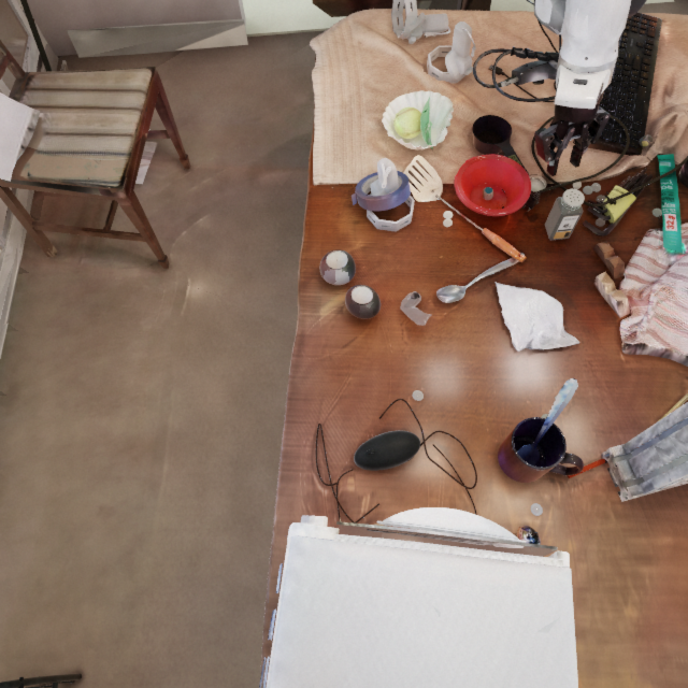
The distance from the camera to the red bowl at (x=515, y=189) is 1.2 m.
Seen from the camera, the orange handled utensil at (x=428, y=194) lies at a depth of 1.2 m.
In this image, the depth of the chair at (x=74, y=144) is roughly 1.7 m.
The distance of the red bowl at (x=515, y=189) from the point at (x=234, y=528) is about 1.2 m.
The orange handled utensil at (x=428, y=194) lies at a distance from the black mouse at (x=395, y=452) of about 0.6 m.
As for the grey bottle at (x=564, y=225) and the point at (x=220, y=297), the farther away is the point at (x=220, y=297).
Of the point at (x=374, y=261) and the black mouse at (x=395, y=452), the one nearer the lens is the black mouse at (x=395, y=452).
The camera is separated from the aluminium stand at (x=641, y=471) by 0.9 m.
